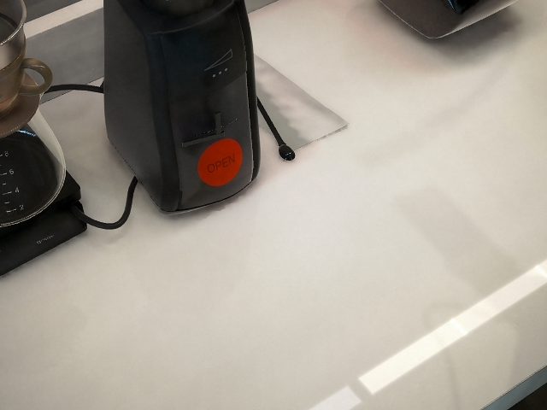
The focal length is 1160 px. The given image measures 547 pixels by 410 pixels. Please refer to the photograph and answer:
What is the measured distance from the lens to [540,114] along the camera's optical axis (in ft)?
4.354

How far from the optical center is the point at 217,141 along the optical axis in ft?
3.776

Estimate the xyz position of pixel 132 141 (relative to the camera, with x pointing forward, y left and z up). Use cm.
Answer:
(119.2, 14.5, 6.6)

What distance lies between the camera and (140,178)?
121.3 cm

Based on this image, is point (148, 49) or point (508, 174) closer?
point (148, 49)

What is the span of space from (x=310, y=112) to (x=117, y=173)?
0.765ft

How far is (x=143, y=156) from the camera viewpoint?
1184mm

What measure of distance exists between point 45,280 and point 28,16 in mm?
297

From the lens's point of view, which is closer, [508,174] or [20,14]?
[20,14]

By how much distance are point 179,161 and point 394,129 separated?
11.03 inches

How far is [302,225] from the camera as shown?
120.2 centimetres

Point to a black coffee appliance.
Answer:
(162, 46)

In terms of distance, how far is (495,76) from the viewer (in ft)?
4.490

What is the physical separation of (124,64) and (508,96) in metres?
0.471

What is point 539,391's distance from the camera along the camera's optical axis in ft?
3.841

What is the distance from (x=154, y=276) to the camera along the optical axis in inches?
45.33

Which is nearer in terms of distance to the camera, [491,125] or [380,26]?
[491,125]

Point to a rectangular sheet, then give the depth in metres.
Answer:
(287, 102), 1.323 metres

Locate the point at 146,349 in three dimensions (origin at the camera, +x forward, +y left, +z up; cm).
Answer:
(109.3, 12.0, -13.7)
